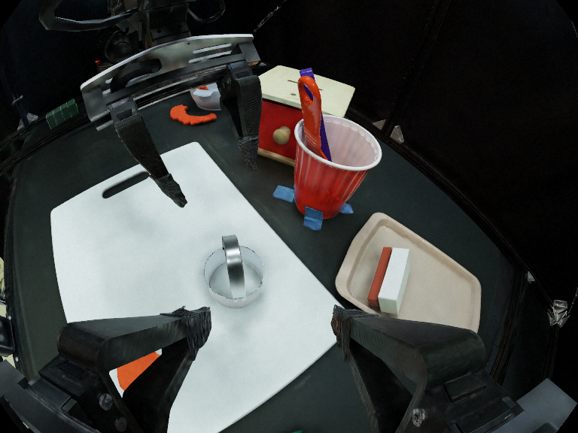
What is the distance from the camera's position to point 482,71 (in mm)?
257

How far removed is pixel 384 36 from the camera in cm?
36.2

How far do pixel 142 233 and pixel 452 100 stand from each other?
545mm

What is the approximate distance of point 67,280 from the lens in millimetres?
188

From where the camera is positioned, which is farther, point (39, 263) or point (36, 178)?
point (36, 178)

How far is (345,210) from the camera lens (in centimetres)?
33.1

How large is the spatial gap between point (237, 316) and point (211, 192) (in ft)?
0.550

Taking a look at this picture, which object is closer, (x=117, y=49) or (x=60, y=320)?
(x=60, y=320)

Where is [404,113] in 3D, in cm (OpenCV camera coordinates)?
(24.4, -21.8, 42.6)

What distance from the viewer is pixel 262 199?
1.046 ft

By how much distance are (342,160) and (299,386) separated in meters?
0.274

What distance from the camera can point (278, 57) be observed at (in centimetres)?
61.2

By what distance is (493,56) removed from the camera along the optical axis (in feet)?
0.741

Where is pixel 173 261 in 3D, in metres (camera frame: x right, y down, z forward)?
(-0.127, 0.050, 0.237)

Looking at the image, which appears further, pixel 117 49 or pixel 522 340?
pixel 117 49

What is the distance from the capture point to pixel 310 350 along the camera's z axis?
20.6 centimetres

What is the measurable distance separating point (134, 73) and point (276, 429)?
12.27 inches

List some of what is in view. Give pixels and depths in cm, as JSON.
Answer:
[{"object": "round cutter", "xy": [232, 260], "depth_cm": 17.2}, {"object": "curved orange-red strip", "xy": [176, 114], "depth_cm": 40.9}, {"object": "red cup", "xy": [350, 146], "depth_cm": 29.0}, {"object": "white rectangular block", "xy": [389, 292], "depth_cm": 22.0}]
